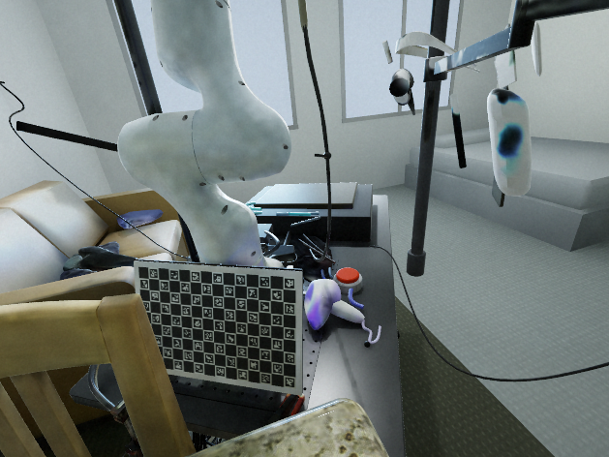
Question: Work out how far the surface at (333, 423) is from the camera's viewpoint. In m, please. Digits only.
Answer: 0.211

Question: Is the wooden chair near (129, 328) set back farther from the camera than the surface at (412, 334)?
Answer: Nope

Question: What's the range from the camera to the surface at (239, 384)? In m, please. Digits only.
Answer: 0.459

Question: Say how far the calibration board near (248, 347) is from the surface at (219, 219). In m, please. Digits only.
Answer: 0.210

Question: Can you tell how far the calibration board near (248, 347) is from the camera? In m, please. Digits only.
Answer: 0.448

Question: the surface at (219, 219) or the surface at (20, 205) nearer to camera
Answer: surface at (219, 219)

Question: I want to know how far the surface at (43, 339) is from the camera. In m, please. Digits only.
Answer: 0.256

